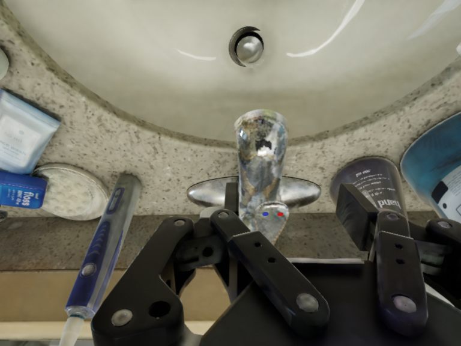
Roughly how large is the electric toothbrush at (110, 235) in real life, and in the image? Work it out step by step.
Actual size: about 15.0 cm
Endpoints: (79, 314), (134, 175)
Size in pixels = sqrt((134 - 79)^2 + (314 - 175)^2) = 149 px
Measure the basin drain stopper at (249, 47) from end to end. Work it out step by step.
Actual size: about 3.5 cm
Endpoints: (249, 36), (249, 63)
Size in pixels = 63 - 36 = 27 px
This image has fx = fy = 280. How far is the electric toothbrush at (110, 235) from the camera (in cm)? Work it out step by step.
Distance from the camera = focal length * actual size / size in pixels = 280 * 15.0 / 149 = 28.2 cm
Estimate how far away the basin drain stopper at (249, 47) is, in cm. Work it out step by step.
Distance from the camera = focal length * actual size / size in pixels = 280 * 3.5 / 27 = 36.3 cm
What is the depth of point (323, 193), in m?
0.348
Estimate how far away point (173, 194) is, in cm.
35.0
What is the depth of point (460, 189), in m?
0.237
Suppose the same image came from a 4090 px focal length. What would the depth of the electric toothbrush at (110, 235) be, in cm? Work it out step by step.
Distance from the camera = focal length * actual size / size in pixels = 4090 * 15.0 / 149 = 411.7 cm
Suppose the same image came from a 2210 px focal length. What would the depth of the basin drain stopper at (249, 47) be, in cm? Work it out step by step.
Distance from the camera = focal length * actual size / size in pixels = 2210 * 3.5 / 27 = 286.5 cm
